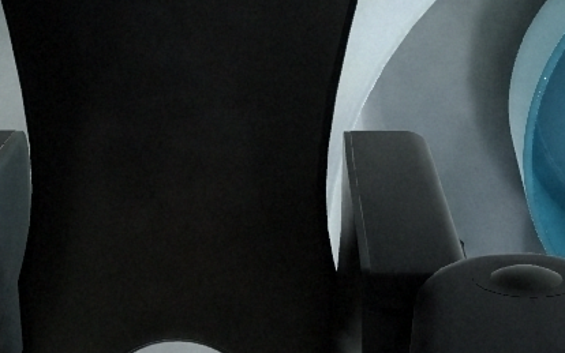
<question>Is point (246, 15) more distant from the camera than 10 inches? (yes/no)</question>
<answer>no</answer>
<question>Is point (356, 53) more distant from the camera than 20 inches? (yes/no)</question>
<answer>no</answer>
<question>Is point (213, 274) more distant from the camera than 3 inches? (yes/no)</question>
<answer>yes</answer>
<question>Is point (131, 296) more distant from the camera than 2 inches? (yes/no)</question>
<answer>yes</answer>
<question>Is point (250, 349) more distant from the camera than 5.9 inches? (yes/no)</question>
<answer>no</answer>
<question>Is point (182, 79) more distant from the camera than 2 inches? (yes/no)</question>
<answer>yes</answer>
